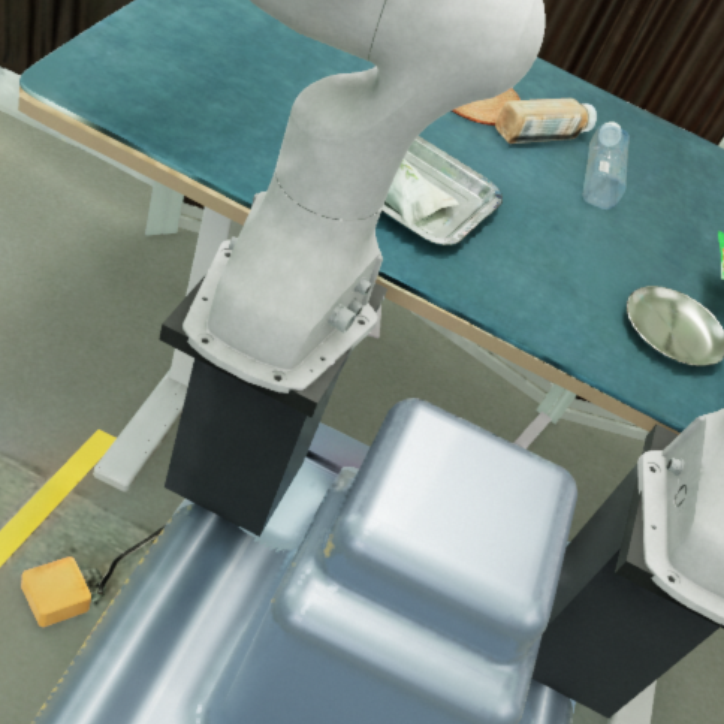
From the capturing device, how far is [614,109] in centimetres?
155.7

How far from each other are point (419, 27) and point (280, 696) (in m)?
0.626

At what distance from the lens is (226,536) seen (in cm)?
120.8

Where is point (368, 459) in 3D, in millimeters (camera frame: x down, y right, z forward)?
(93, 6, 888)

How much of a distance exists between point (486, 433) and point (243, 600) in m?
0.418

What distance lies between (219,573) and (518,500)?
1.501 ft

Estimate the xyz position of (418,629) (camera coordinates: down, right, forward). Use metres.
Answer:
(0.242, 0.051, 0.844)

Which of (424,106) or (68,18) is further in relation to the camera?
(68,18)

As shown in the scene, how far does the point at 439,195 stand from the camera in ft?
3.954

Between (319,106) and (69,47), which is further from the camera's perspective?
(69,47)

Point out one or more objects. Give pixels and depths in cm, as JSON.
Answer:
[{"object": "clear bottle", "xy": [600, 154], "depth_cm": 134.3}, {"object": "orange block", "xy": [72, 590], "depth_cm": 145.7}, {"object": "metal plate", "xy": [678, 332], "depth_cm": 119.2}, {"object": "white snack bag", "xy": [409, 184], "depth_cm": 116.9}, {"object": "beige bottle", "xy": [510, 121], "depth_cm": 137.6}]

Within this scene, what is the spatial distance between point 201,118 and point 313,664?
69.9 centimetres

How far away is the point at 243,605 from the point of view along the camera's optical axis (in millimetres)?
1156

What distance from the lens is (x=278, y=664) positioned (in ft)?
2.887

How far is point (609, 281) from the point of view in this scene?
1.227 m

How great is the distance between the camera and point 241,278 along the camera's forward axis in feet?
2.945

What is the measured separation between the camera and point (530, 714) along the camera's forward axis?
3.788ft

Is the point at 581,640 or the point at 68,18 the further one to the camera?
the point at 68,18
